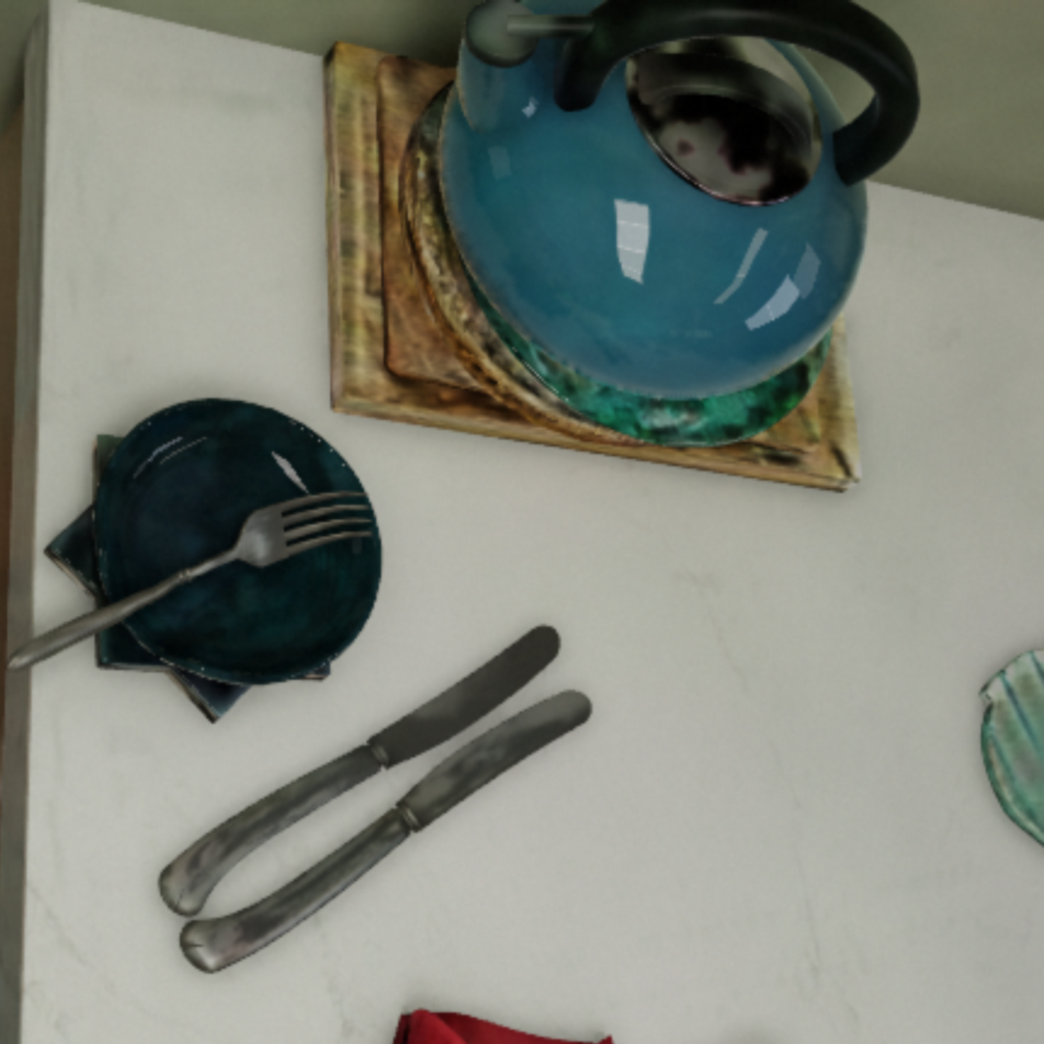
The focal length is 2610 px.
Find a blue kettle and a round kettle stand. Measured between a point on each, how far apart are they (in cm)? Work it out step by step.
Blue kettle: pixel (603, 214), depth ≈ 111.2 cm
Round kettle stand: pixel (479, 355), depth ≈ 118.9 cm
Offset across the image ≈ 7.8 cm
Depth offset = 118.9 - 111.2 = 7.7 cm
Total distance = √(offset across the image² + depth offset²) = √(7.8² + 7.7²) = 11.0 cm
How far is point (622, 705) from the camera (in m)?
1.203
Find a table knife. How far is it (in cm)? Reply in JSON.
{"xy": [537, 649], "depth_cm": 118.5}
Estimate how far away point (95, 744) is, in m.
1.076
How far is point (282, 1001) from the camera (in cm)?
107.2
